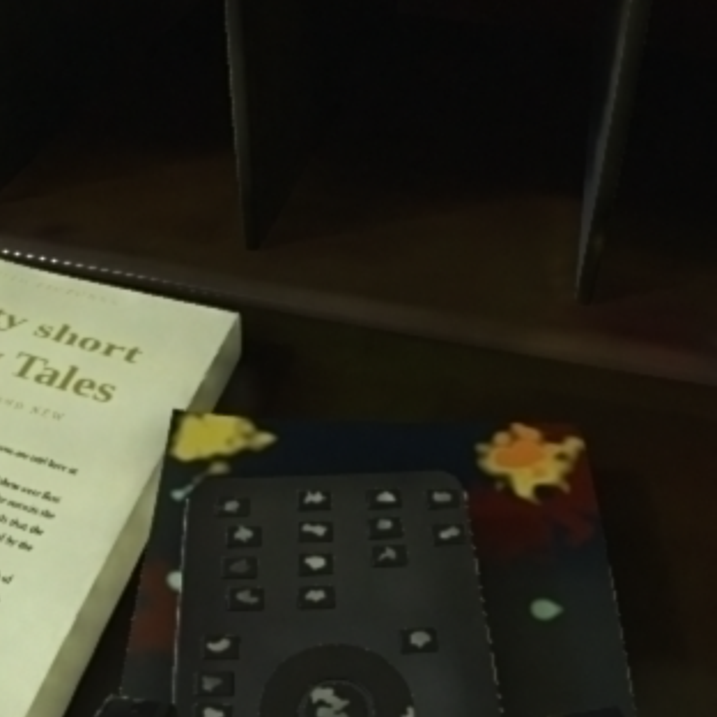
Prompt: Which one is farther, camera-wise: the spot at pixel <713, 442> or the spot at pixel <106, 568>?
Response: the spot at pixel <713, 442>

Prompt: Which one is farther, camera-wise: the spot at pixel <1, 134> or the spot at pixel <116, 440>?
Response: the spot at pixel <1, 134>

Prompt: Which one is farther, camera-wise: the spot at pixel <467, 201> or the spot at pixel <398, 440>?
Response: the spot at pixel <467, 201>

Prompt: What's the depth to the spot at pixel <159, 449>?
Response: 0.229 m

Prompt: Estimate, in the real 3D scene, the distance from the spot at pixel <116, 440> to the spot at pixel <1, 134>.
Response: 0.179 m

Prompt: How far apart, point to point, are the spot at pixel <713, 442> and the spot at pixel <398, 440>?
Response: 0.108 m

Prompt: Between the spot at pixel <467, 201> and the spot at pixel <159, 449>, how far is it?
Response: 0.172 m

